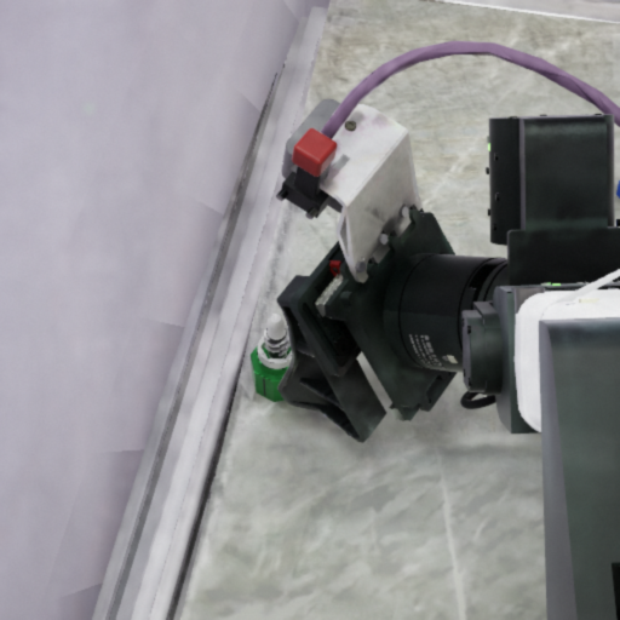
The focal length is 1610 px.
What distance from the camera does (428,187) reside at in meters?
1.022

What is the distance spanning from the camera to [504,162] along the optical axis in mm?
720

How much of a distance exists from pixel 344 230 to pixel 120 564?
264mm

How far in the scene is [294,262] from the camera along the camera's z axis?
3.243 ft

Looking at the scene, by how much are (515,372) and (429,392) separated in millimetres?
184

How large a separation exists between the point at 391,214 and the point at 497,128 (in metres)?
0.081

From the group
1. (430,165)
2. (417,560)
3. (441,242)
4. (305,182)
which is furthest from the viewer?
(430,165)

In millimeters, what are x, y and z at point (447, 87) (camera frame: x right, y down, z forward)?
(92, -148, 1073)

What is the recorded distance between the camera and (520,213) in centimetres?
71.6

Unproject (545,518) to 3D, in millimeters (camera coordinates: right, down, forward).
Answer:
(67, 60, 459)

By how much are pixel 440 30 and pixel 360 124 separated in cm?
36.3

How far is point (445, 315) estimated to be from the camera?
755 millimetres

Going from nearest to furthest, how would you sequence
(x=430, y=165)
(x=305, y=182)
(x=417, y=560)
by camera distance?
(x=305, y=182), (x=417, y=560), (x=430, y=165)

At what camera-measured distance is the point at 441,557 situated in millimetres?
869

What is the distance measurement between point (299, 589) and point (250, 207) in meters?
0.308

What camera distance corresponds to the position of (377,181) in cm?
75.6

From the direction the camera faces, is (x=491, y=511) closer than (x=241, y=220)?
Yes

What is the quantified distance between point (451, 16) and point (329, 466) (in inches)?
14.53

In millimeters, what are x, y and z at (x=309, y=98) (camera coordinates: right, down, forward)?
(0, -141, 1069)

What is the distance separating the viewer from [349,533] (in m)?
0.878

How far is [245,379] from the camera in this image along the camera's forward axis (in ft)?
3.079

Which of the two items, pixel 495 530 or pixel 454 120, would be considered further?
pixel 454 120

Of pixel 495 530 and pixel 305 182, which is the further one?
pixel 495 530
